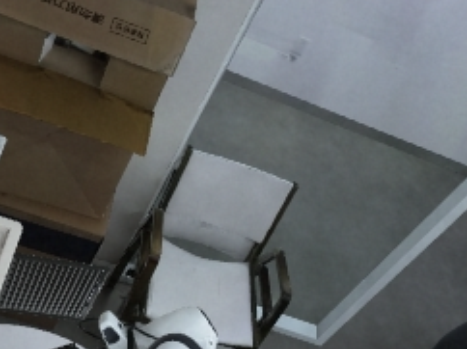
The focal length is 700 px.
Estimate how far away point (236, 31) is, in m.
2.170
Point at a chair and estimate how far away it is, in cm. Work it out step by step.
Position in the image: (209, 176)
Edges: (142, 223), (291, 286)
Size in the image = √((291 - 142)² + (286 - 223)²) = 162 px
Real size ≈ 62.6 cm
Distance from the camera = focal length × real size / size in the image = 700 × 62.6 / 162 = 270.5 cm
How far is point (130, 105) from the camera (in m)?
1.972
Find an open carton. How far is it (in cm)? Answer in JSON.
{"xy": [101, 101], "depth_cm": 193.9}
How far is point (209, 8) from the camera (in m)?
2.123
